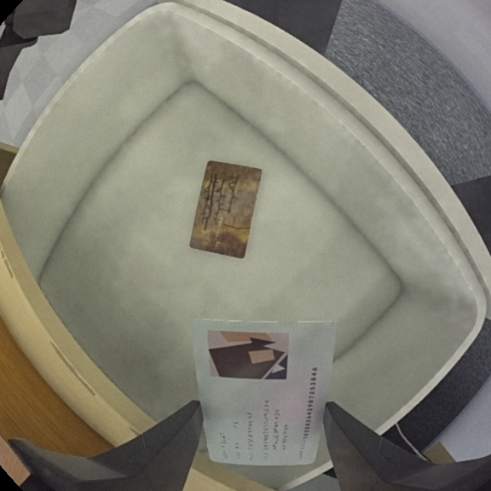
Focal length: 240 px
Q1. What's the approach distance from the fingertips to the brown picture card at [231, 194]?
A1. 13.3cm.

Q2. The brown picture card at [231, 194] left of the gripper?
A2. Yes.

